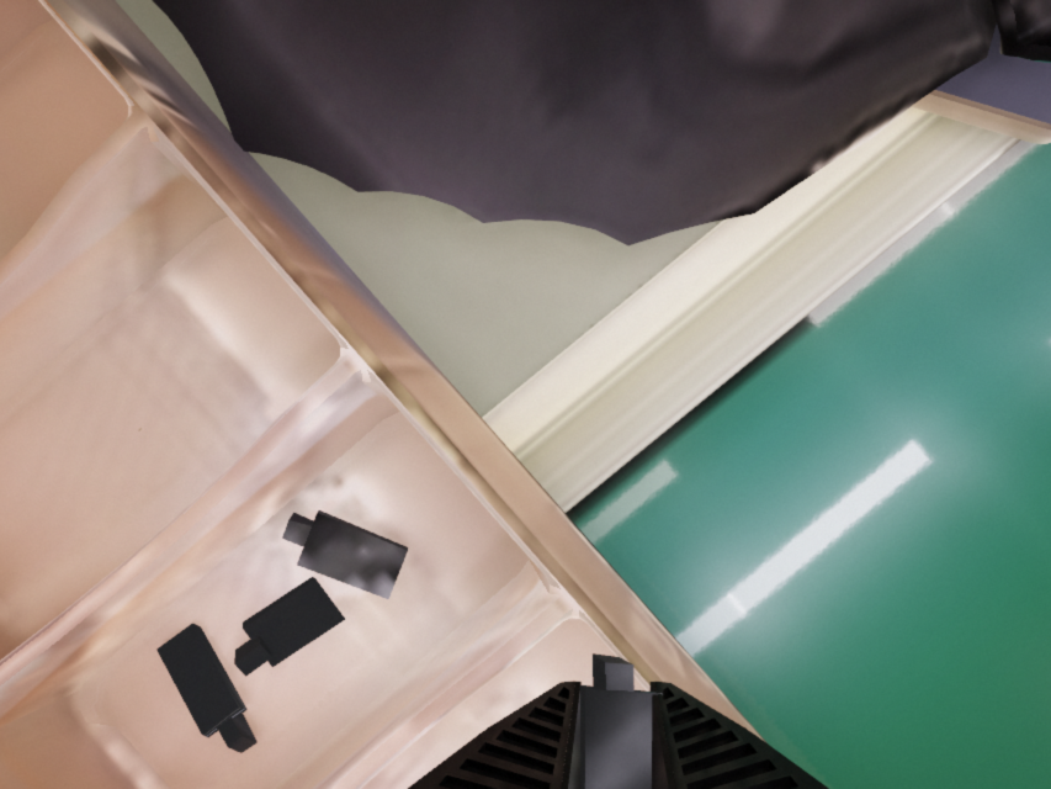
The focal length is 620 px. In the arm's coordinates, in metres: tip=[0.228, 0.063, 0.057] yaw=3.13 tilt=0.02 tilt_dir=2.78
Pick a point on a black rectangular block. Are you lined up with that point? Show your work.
Black rectangular block: pixel (309, 621)
Spot straight below the gripper: (610, 634)
Offset right in the image: about -0.092 m
Offset up in the image: about 0.005 m
Image right, in the arm's axes = (cos(yaw), sin(yaw)) = (cos(3.13), sin(3.13)) = (-1.000, 0.012)
Image up, in the arm's axes = (-sin(yaw), cos(yaw)) = (-0.012, -1.000)
Move = offset right * image right + offset up * image up = -0.092 * (-1.000, 0.012) + 0.005 * (-0.012, -1.000) = (0.092, -0.006) m
New position = tip + move = (0.228, 0.063) + (0.092, -0.006) = (0.320, 0.057) m
Distance to move = sqrt(0.092^2 + (-0.006)^2) = 0.092 m
Lined up (within 0.02 m)? 0.092 >= 0.02, so no
